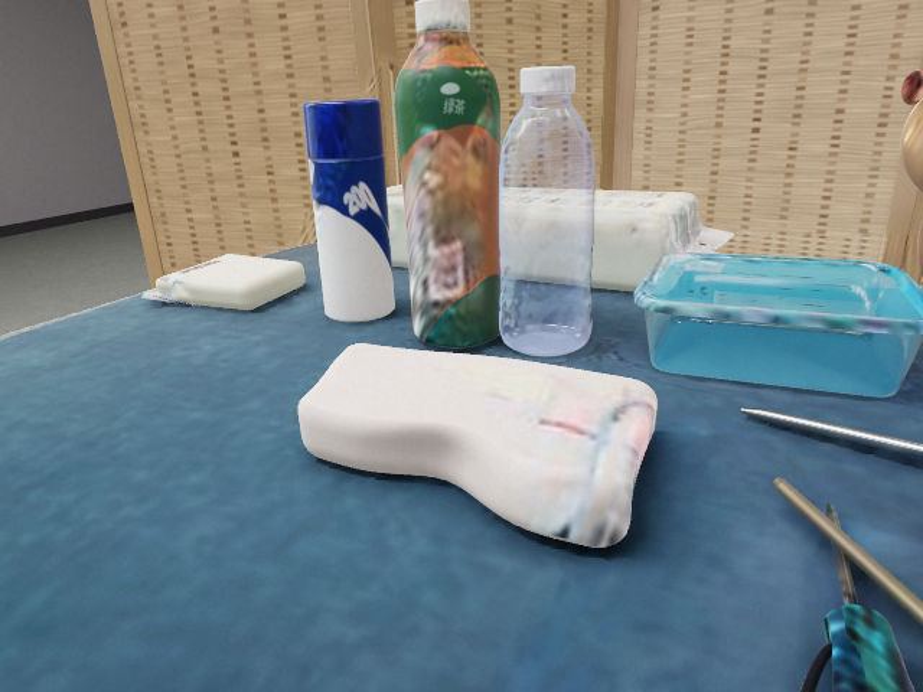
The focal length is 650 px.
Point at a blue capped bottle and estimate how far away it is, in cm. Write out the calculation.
Position in the image: (359, 293)
Opposite edges: (346, 158), (358, 321)
Size in pixels = √((358 − 346)² + (321 − 158)²) = 163 px
Actual size ≈ 11.3 cm
Depth = focal length × actual size ÷ size in pixels = 650 × 11.3 ÷ 163 = 45.1 cm
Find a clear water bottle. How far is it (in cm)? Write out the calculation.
Position in the image: (551, 231)
Opposite edges: (547, 94), (547, 356)
Size in pixels = 356 − 94 = 262 px
Actual size ≈ 14.8 cm
Depth = focal length × actual size ÷ size in pixels = 650 × 14.8 ÷ 262 = 36.7 cm
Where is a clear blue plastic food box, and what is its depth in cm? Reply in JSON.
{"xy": [746, 343], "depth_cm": 34.1}
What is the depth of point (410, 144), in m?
0.38
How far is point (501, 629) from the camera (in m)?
0.20
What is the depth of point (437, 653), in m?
0.19
